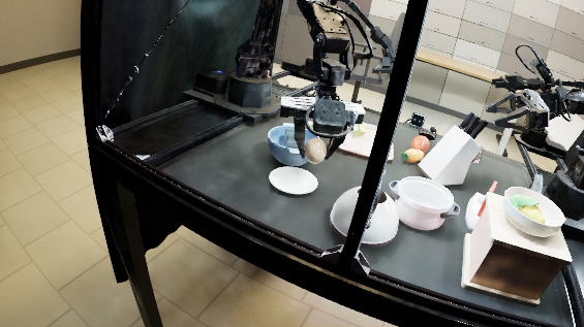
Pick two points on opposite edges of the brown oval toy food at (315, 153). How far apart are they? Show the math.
Real size ≈ 4.9 cm
Edges: (315, 138), (315, 163)
Size in pixels = 163 − 138 = 25 px
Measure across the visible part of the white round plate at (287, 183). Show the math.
Real size ≈ 9.8 cm
Edges: (270, 180), (317, 180)
Size in pixels = 317 − 270 = 47 px
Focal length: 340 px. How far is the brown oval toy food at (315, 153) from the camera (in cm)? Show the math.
Depth = focal length × real size ÷ size in pixels = 340 × 4.9 ÷ 25 = 66.6 cm
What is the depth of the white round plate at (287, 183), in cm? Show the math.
Depth = focal length × real size ÷ size in pixels = 340 × 9.8 ÷ 47 = 70.9 cm
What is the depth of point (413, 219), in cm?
59.1
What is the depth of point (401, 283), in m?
0.45
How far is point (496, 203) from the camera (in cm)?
52.3
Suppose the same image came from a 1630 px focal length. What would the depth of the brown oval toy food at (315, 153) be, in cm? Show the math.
Depth = focal length × real size ÷ size in pixels = 1630 × 4.9 ÷ 25 = 319.5 cm
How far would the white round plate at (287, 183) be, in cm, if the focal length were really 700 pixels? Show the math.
Depth = focal length × real size ÷ size in pixels = 700 × 9.8 ÷ 47 = 146.0 cm
